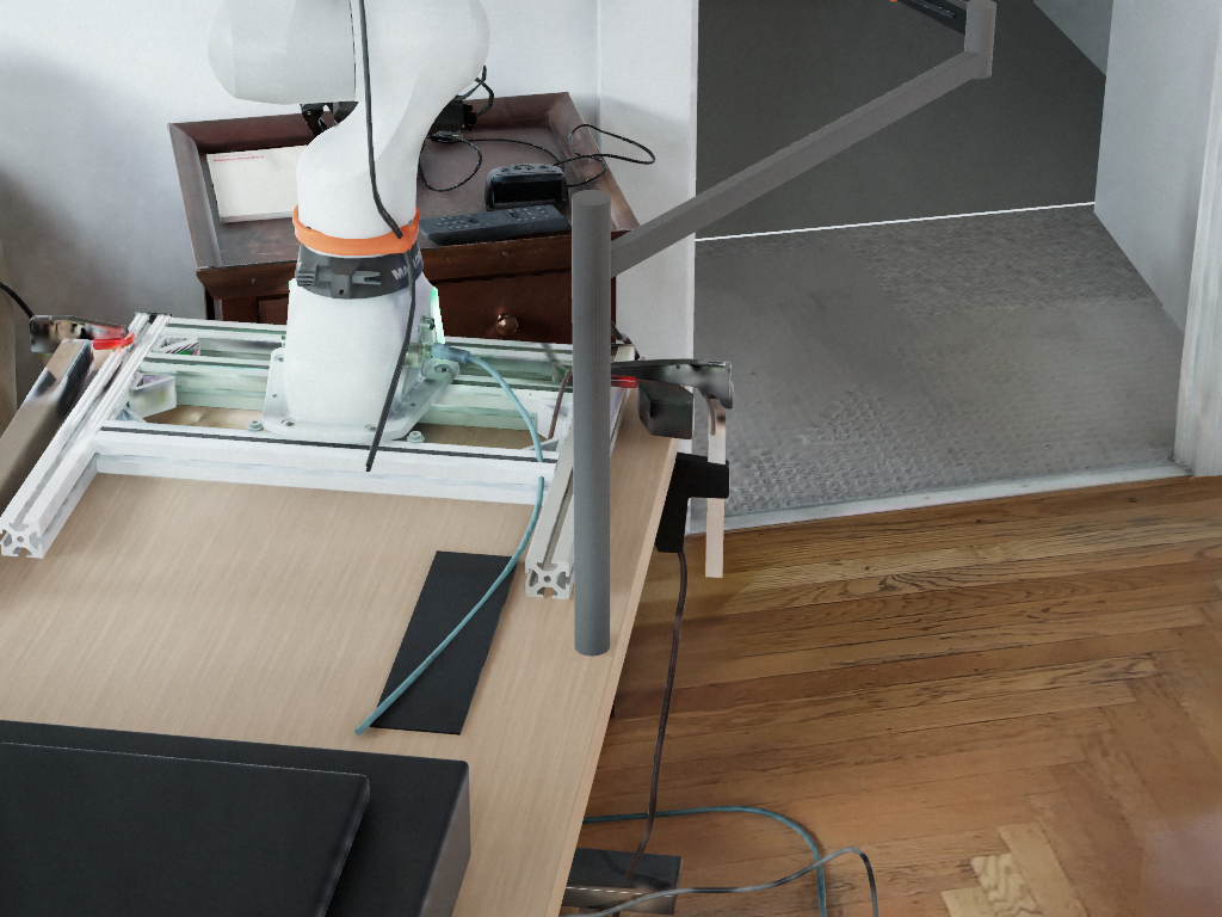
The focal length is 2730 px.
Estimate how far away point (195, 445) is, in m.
2.524
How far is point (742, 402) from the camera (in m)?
4.194
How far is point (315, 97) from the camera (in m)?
2.477
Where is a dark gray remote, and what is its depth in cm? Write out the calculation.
Pixel: (545, 220)
Edges: (423, 234), (565, 217)
Span in pixels = sqrt((565 - 423)^2 + (234 - 217)^2) = 143 px
Physical span: about 17.3 cm
Depth = focal length * physical span / span in pixels = 2730 * 17.3 / 143 = 330.3 cm
